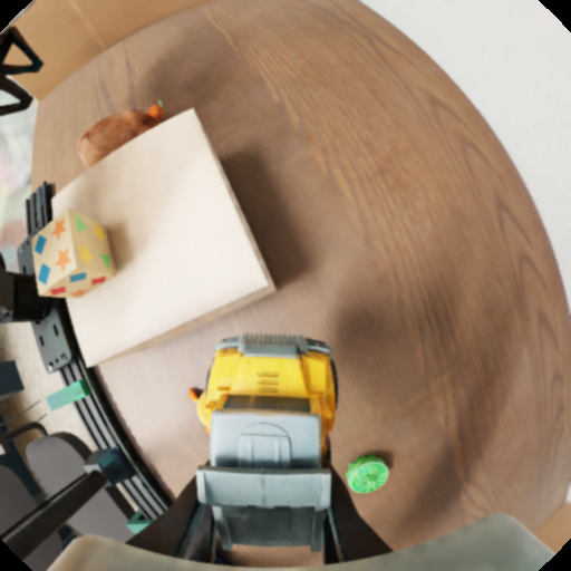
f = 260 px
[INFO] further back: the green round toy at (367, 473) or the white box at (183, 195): the green round toy
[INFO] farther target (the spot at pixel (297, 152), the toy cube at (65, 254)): the spot at pixel (297, 152)
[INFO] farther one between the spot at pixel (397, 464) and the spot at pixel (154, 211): the spot at pixel (397, 464)
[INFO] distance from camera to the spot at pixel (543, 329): 27.8 centimeters
